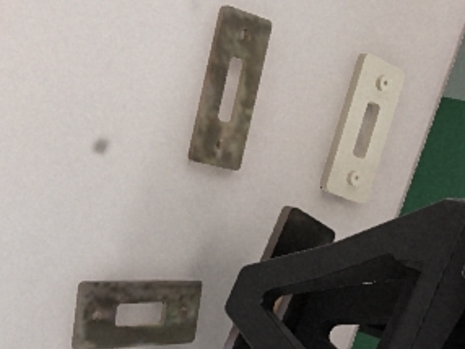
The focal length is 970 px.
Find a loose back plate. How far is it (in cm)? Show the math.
Location: (202, 148)
Edges: (213, 165), (247, 12)
Span in pixels = √((247 - 213)² + (165 - 12)²) = 157 px
Physical span ≈ 4.6 cm
Depth = focal length × physical span / span in pixels = 970 × 4.6 / 157 = 28.4 cm
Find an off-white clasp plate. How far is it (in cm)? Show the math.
Location: (382, 77)
Edges: (342, 196), (383, 60)
Span in pixels = √((383 - 342)² + (196 - 60)²) = 142 px
Physical span ≈ 4.7 cm
Depth = focal length × physical span / span in pixels = 970 × 4.7 / 142 = 32.1 cm
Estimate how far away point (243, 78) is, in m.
0.295
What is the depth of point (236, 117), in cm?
29.6
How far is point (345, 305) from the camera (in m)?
0.278
